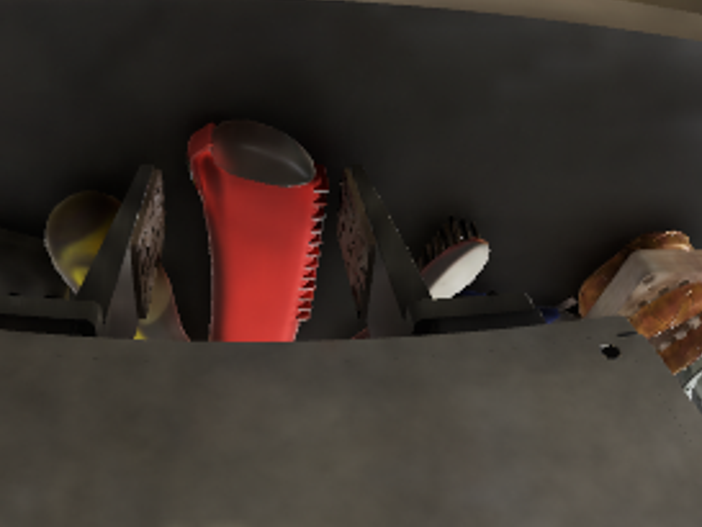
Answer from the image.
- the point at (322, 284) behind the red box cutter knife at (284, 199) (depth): 5.6cm
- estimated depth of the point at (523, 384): 10.0cm
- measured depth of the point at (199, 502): 7.6cm
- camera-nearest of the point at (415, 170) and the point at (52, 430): The point at (52, 430)
